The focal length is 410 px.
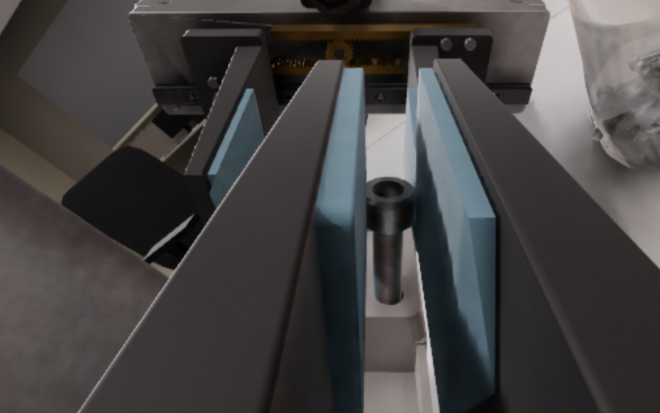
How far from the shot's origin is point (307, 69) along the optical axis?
15.1 centimetres

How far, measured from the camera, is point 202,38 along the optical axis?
0.14m

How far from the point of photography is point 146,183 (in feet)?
6.12

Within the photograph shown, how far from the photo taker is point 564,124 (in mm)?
288

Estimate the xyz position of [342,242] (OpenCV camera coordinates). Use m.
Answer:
(0.001, 0.002, 0.032)

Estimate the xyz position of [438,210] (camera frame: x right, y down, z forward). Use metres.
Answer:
(0.012, 0.000, 0.044)

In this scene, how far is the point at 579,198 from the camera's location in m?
0.03

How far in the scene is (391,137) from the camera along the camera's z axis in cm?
51.5

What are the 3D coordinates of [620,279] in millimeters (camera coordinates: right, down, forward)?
(17, 4, 22)

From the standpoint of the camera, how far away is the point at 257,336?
0.071 ft

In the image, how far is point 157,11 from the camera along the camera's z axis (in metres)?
0.15

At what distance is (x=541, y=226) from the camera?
26 mm
